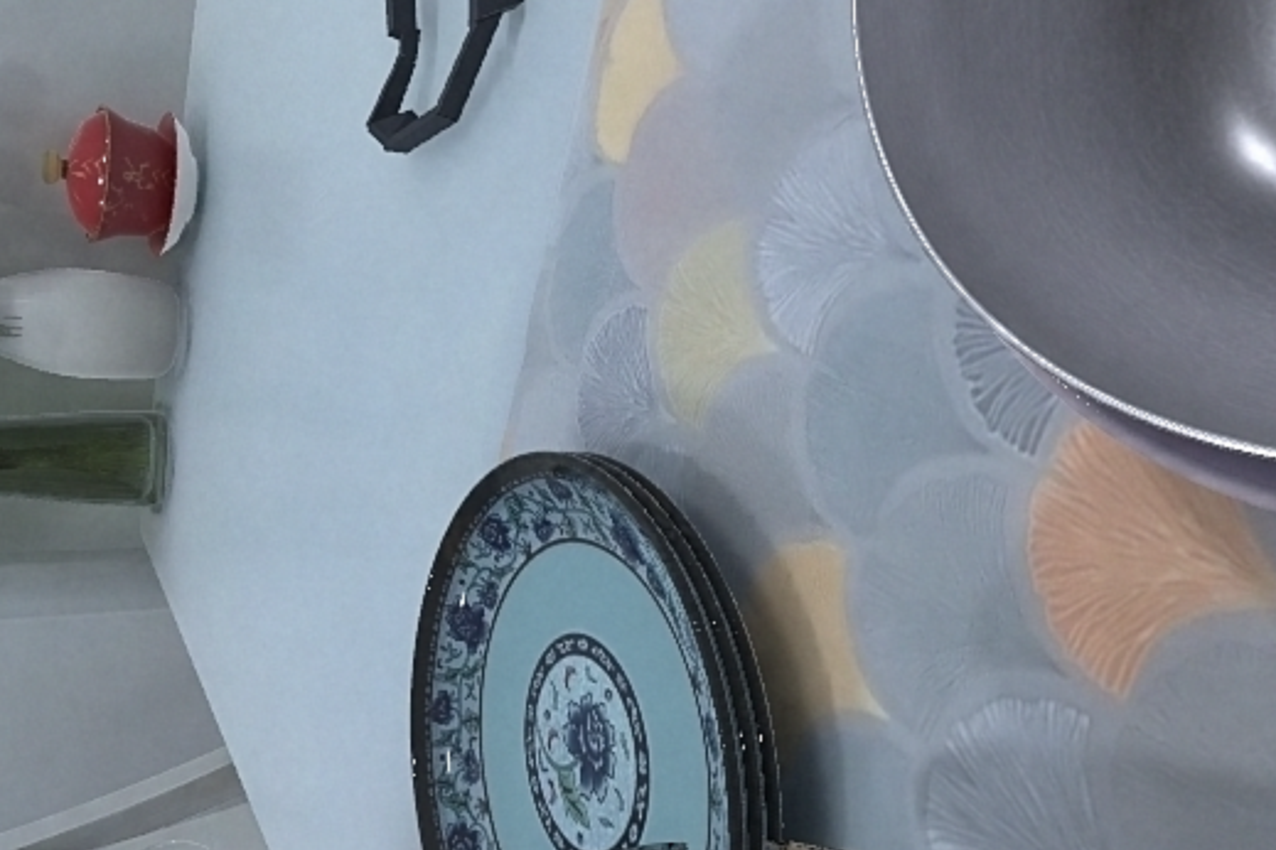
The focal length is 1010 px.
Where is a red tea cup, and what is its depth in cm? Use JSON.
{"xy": [131, 178], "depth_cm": 77.1}
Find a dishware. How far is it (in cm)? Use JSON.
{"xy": [158, 239], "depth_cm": 85.1}
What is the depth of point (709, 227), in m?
0.290
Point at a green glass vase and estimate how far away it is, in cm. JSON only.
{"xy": [138, 443], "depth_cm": 83.3}
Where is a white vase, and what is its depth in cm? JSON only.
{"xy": [97, 327], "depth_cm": 80.2}
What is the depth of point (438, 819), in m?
0.350
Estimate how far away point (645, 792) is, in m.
0.276
